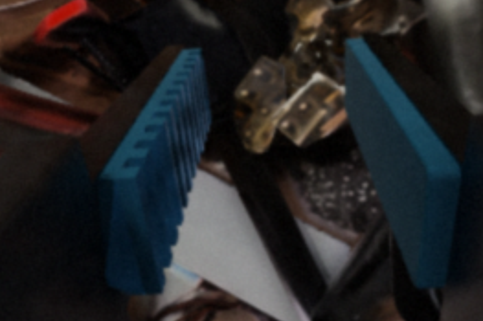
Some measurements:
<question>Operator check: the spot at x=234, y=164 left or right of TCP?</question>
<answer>Left</answer>
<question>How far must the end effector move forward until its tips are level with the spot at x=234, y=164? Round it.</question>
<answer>0.13 m</answer>
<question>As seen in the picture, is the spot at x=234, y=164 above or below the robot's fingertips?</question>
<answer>Below</answer>
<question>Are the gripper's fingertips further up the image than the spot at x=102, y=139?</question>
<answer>Yes</answer>
